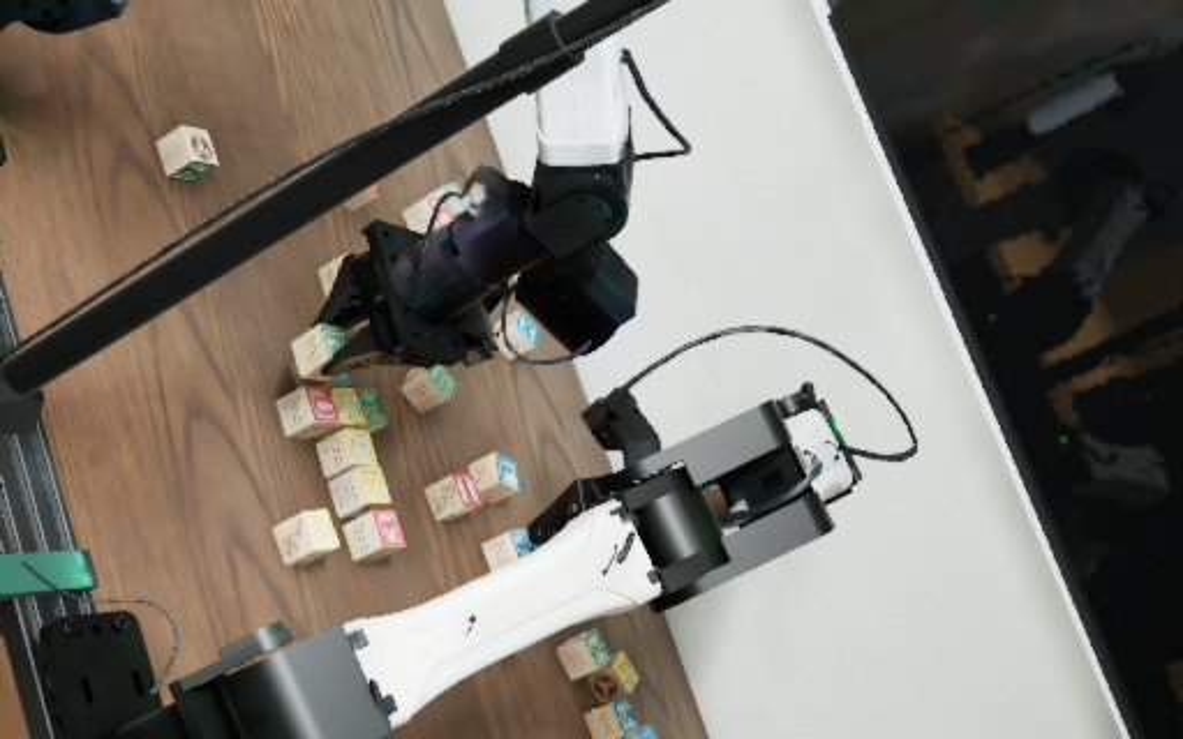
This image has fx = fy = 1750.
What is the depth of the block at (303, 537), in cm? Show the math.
Real size ≈ 4.2 cm
Edge pixels: (279, 550), (332, 524)
Size in the image = √((332 − 279)² + (550 − 524)²) = 59 px
Depth = focal length × real size ÷ size in the image = 1750 × 4.2 ÷ 59 = 124.6 cm
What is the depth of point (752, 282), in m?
1.671
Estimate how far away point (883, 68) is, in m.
1.653
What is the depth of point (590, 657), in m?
1.494
